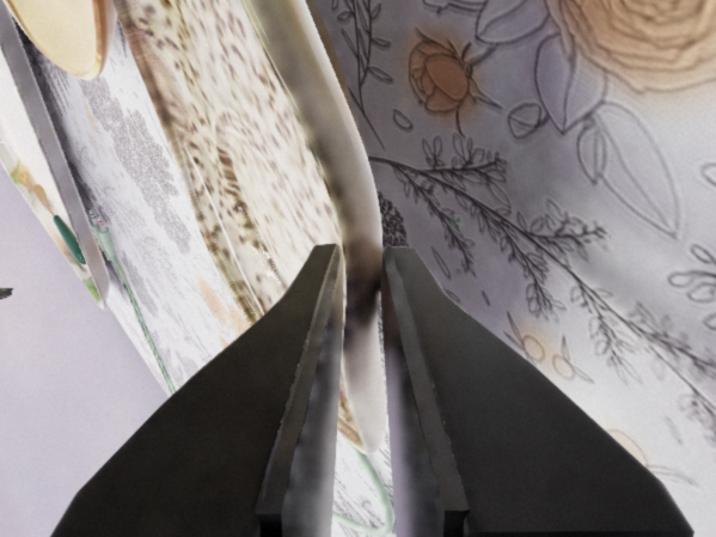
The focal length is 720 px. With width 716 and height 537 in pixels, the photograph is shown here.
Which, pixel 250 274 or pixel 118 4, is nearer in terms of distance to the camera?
pixel 118 4

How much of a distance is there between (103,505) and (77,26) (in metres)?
0.273

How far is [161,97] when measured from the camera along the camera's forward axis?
216 mm

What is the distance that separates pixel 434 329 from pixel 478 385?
0.016 meters

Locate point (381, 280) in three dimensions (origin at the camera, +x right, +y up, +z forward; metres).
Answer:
(0.005, -0.002, 0.136)

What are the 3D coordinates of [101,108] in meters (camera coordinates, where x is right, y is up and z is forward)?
(-0.146, 0.091, 0.407)

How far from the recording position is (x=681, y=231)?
121 millimetres

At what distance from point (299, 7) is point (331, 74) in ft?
0.035

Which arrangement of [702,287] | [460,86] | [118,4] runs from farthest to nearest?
[118,4] > [460,86] > [702,287]

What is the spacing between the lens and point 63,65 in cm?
29.9

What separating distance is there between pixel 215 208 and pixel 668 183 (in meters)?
0.156

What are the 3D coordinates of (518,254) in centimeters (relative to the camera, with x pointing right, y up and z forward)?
(3.6, 0.3, 16.0)

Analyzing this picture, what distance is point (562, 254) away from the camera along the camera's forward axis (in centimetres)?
14.8

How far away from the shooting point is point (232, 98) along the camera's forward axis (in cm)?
17.2

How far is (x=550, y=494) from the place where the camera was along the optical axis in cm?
7.1

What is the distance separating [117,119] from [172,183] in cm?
6.1

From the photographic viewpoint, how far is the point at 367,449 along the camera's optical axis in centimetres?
17.1

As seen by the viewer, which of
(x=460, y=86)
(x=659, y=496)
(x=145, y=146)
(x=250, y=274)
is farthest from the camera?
(x=145, y=146)

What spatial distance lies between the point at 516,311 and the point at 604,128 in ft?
0.189

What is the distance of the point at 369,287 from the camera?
12.5cm

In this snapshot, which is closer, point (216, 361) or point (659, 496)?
point (659, 496)

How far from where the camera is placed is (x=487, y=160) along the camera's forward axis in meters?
0.154

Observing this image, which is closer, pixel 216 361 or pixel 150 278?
pixel 216 361
